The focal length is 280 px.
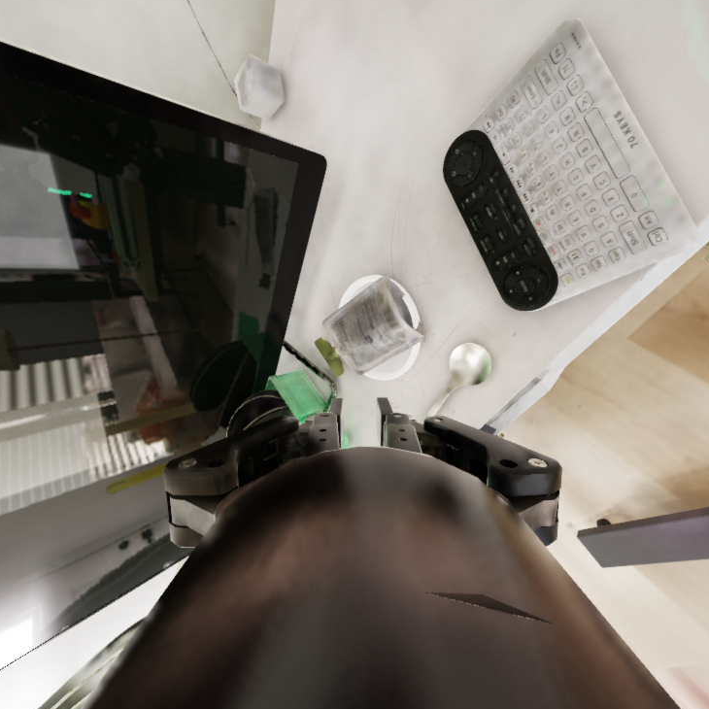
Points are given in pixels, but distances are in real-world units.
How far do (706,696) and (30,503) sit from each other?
4.719 ft

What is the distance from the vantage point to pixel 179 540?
0.090 m

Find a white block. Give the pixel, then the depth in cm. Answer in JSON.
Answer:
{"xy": [266, 85], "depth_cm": 32.2}

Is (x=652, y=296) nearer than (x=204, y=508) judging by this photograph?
No

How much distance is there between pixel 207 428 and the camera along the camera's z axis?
1.401 ft

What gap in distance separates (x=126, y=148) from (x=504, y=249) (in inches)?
10.13

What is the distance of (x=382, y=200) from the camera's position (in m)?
0.280

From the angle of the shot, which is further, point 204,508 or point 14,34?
point 14,34

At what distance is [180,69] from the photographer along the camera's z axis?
1.156 feet

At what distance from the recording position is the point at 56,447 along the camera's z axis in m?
0.290

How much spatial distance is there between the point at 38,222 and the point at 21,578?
52.4 cm

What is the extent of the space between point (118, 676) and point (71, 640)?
6.030ft

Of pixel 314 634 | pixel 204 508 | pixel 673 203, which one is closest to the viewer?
pixel 314 634

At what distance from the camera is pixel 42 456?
287 mm

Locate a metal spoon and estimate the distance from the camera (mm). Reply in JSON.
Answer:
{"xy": [470, 370], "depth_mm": 253}

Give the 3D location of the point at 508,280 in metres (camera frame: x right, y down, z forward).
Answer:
(0.106, -0.050, 0.192)

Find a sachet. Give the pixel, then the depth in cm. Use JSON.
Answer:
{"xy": [379, 335], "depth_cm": 27.8}

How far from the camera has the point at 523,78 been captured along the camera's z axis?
16.0 centimetres

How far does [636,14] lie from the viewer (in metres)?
0.149

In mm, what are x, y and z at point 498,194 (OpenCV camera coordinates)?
(94, -104, 183)
